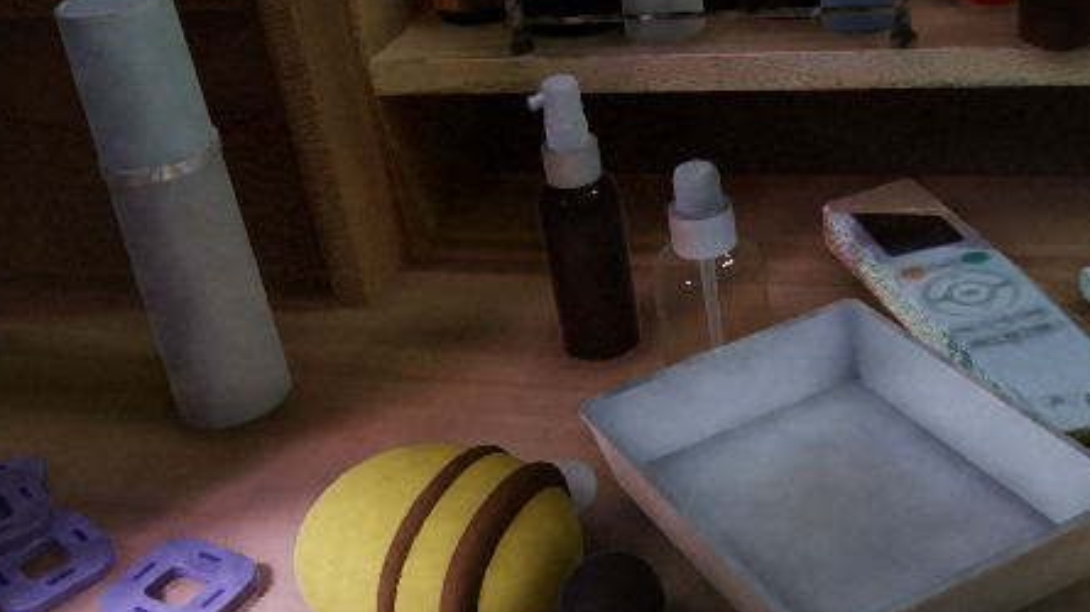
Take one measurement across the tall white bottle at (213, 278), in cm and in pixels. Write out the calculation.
True size ≈ 4.5 cm
Edge pixels: (142, 300), (256, 266)
Size in the image = √((256 − 142)² + (300 − 266)²) = 119 px
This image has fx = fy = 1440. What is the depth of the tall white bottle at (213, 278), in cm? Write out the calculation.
Distance = focal length × true size ÷ size in the image = 1440 × 4.5 ÷ 119 = 54.5 cm
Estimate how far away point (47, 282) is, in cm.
73.1
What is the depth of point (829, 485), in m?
0.48
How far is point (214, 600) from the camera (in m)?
0.47
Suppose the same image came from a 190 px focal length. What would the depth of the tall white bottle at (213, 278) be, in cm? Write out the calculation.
Distance = focal length × true size ÷ size in the image = 190 × 4.5 ÷ 119 = 7.2 cm
